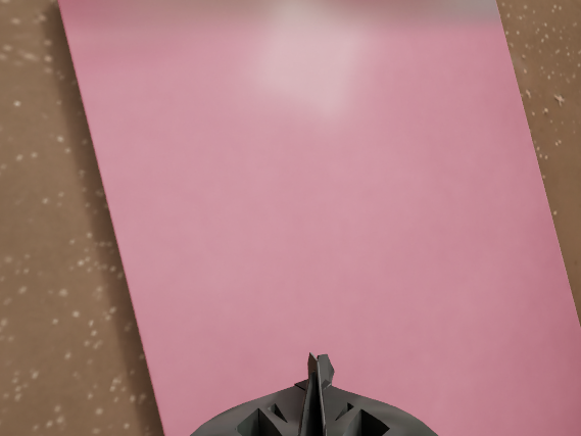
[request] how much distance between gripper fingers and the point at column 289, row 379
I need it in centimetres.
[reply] ~7.5 cm.
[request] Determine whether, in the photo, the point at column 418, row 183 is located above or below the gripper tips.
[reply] Above.
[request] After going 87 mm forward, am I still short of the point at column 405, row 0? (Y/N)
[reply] Y.
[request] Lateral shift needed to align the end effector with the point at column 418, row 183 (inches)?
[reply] 2.0 in to the right.
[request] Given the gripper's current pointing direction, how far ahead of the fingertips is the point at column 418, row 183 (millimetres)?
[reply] ~106 mm.
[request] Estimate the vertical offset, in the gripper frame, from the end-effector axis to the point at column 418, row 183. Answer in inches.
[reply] 1.6 in up.
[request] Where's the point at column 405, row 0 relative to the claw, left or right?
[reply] Right.
